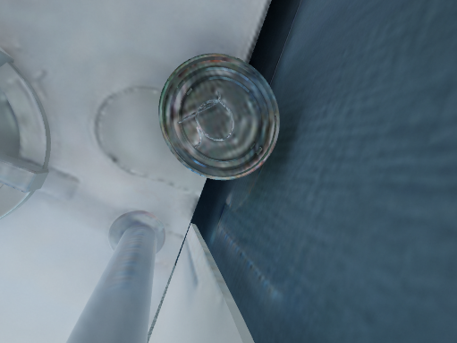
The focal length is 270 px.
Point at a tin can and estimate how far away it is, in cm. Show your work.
Location: (223, 105)
Opposite edges: (219, 53), (219, 179)
Apparent span = 179 − 53 = 126 px
Actual span ≈ 6.5 cm
Distance = focal length × actual span ÷ apparent span = 270 × 6.5 ÷ 126 = 13.9 cm
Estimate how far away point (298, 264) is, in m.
0.119
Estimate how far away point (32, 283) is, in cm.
19.4
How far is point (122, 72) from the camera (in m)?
0.191
